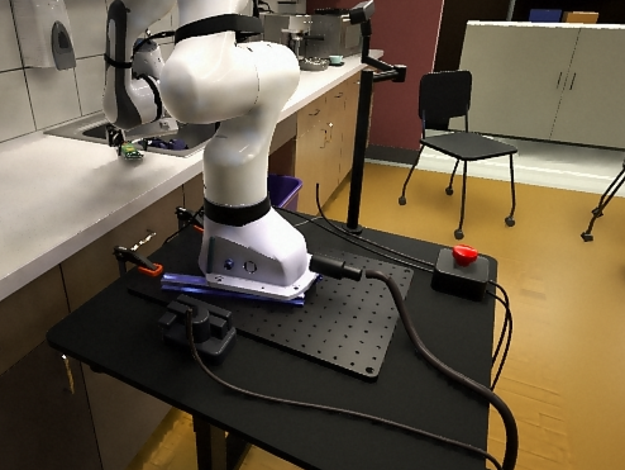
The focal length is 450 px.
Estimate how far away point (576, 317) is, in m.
1.960
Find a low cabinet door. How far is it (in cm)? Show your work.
Position in the image: (327, 186)
Edge pixels: (327, 198), (334, 109)
Span in pixels = sqrt((334 - 327)^2 + (198 - 109)^2) = 89 px
Real span: about 55.6 cm
Depth = focal length * real span / span in pixels = 450 * 55.6 / 89 = 281.1 cm
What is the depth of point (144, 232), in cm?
112.6
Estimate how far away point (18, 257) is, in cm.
79.6
